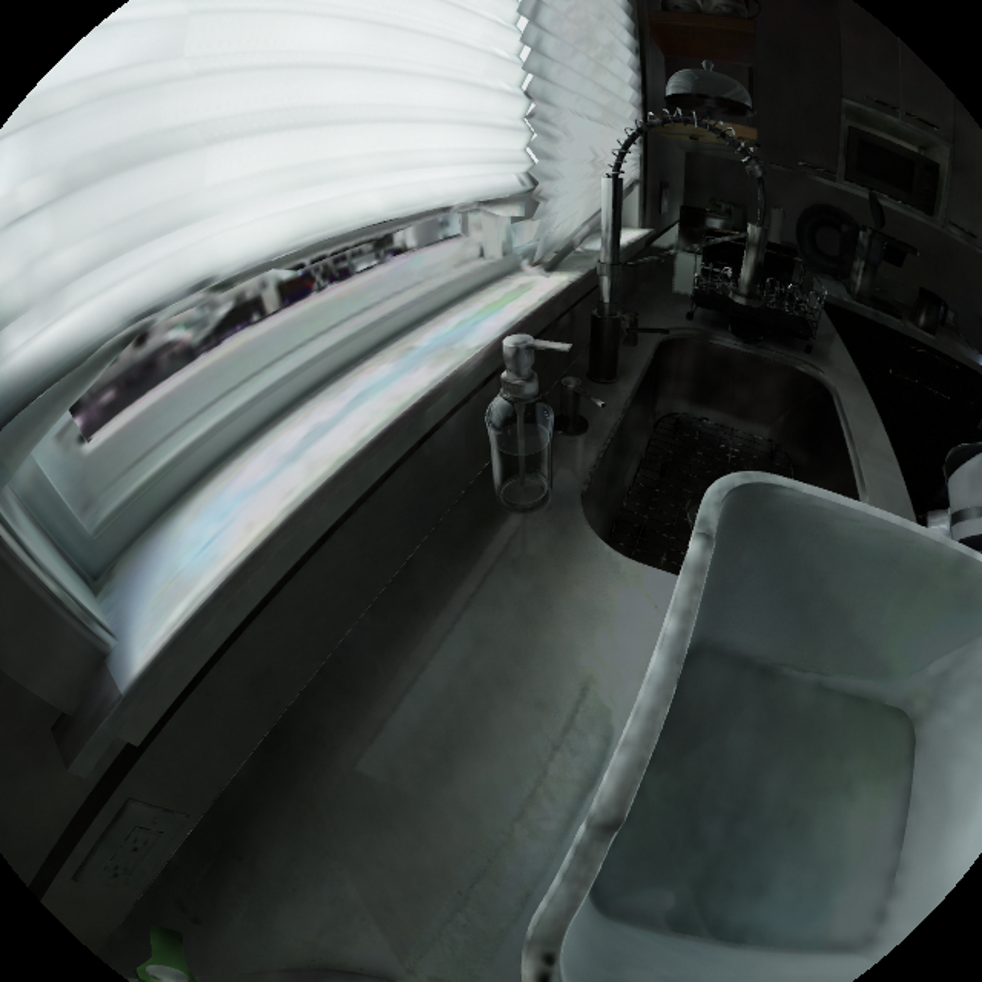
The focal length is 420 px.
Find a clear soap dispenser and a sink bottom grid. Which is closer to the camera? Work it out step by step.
Clear soap dispenser: pixel (528, 476), depth ≈ 42.3 cm
Sink bottom grid: pixel (662, 471), depth ≈ 82.0 cm
Depths: 42.3 < 82.0
Closer to the camera: clear soap dispenser
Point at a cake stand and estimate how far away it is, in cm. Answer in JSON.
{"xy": [685, 98], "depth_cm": 73.5}
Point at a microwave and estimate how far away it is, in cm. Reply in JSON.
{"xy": [847, 175], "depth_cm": 96.0}
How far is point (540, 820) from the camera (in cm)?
24.0
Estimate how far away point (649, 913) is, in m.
0.170
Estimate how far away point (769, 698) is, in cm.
27.7
